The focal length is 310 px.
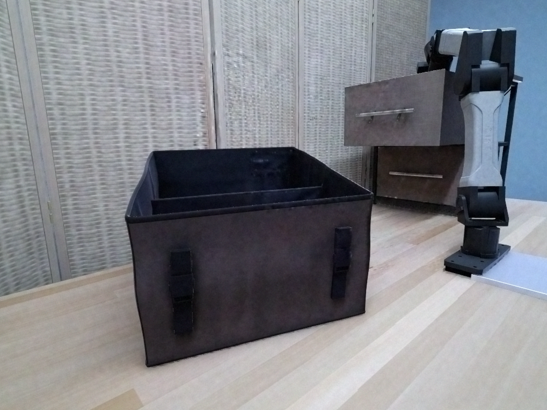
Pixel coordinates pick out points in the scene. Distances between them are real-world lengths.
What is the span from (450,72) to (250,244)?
31.19 inches

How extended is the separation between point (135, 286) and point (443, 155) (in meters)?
1.054

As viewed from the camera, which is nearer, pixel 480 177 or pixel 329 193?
pixel 329 193

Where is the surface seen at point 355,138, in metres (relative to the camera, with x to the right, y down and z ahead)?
(0.282, -0.231, 1.075)

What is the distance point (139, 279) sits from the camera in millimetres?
352

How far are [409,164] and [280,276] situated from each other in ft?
3.048

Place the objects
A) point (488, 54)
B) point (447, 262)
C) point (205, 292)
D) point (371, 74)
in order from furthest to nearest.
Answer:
point (371, 74), point (488, 54), point (447, 262), point (205, 292)

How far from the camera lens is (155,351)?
14.86 inches

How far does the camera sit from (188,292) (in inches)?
14.38

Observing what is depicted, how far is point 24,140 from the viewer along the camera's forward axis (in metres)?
0.676

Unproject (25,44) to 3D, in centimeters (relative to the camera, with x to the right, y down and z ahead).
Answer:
(-53.5, -34.7, 66.9)

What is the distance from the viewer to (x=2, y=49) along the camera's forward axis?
0.629 m

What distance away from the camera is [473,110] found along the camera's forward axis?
641mm

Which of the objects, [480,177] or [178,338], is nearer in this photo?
[178,338]

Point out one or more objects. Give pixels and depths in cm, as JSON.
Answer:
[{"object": "black organizer", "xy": [264, 265], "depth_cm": 40.4}]

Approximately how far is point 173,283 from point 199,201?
200mm

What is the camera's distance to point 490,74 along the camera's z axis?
0.627 m

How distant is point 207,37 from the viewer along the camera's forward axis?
32.19 inches
